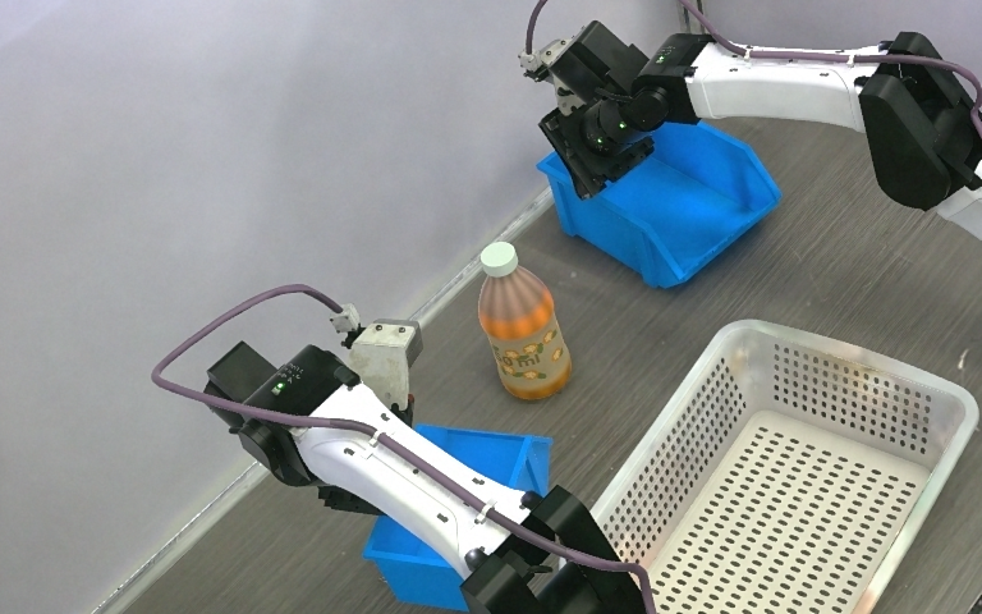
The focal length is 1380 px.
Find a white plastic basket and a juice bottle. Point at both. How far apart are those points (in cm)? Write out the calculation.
White plastic basket: at (742, 343), depth ≈ 139.5 cm
Juice bottle: at (536, 344), depth ≈ 146.2 cm
Offset in the image plane ≈ 20.5 cm
Depth offset = 146.2 − 139.5 = 6.7 cm
Straight-line distance = √(offset in the image plane² + depth offset²) = √(20.5² + 6.7²) = 21.6 cm
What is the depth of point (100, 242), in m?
1.32
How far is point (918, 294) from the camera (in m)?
1.50
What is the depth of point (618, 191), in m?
1.72
